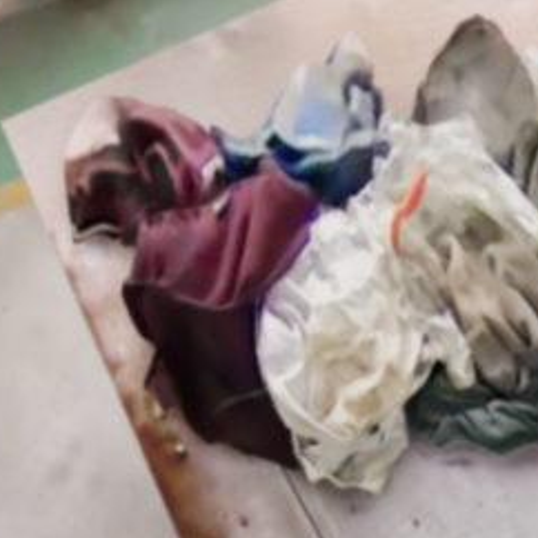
Width across the crumpled glove at x=510, y=303, please. Measure in metres.
=> The width across the crumpled glove at x=510, y=303 works out to 0.082 m.
I'd like the distance from the camera to the maroon cloth at x=114, y=181. Measure in metres.
=> The distance from the camera to the maroon cloth at x=114, y=181 is 0.491 m.
Could you tell me how long the crumpled glove at x=510, y=303 is in the real world in metres?
=> Physically, the crumpled glove at x=510, y=303 is about 0.177 m in length.
What's the spatial distance between the crumpled glove at x=510, y=303 and the maroon cloth at x=114, y=181 in metres?
=> The distance separating the crumpled glove at x=510, y=303 and the maroon cloth at x=114, y=181 is roughly 0.420 m.
